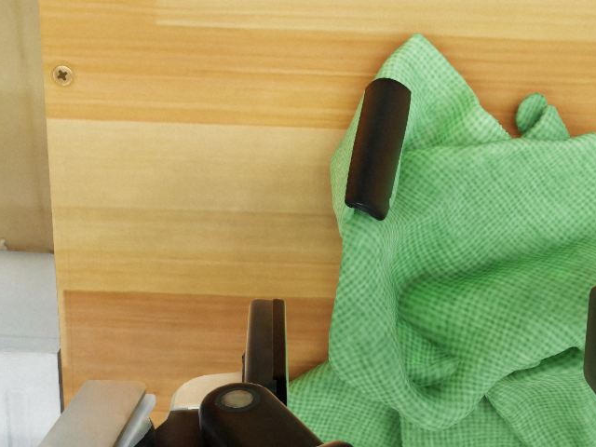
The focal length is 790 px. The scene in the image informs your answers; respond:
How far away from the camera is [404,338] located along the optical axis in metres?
0.233

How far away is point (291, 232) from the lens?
0.268 metres

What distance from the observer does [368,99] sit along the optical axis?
0.764 feet

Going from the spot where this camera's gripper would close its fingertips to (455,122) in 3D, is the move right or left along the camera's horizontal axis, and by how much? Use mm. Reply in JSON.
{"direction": "right", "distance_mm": 20}

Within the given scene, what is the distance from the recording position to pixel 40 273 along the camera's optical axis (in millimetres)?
354

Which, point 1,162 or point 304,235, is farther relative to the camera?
point 1,162

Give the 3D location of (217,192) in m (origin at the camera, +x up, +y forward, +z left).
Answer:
(0.010, 0.263, 0.027)

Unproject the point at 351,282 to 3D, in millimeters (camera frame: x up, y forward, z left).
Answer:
(-16, 209, -14)

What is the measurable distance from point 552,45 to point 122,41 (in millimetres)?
135

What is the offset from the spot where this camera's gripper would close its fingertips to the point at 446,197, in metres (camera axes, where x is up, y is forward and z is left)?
(0.028, 0.067, -0.016)

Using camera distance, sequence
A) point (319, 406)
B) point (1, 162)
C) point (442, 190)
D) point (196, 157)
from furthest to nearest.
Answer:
point (1, 162) > point (319, 406) > point (196, 157) > point (442, 190)

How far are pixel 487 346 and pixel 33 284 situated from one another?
8.05 inches

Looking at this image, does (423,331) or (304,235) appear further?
(304,235)

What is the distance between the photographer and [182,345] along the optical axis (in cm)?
28.1

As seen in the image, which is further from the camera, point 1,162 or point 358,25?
point 1,162

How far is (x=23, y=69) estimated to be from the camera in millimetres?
336

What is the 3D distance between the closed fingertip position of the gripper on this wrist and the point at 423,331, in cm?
6.9

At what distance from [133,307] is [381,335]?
10.1 cm

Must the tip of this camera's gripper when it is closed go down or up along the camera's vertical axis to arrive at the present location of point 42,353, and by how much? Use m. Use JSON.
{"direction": "down", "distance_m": 0.026}

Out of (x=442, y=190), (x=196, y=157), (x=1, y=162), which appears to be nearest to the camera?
(x=442, y=190)

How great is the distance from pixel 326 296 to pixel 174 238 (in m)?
0.056

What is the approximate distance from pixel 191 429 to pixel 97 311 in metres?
0.164

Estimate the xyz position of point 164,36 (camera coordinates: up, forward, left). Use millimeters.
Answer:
(58, 247, 42)

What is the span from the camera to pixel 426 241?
241 mm

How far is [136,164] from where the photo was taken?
10.22 inches

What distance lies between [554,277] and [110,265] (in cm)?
14.4

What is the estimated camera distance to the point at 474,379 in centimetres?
22.4
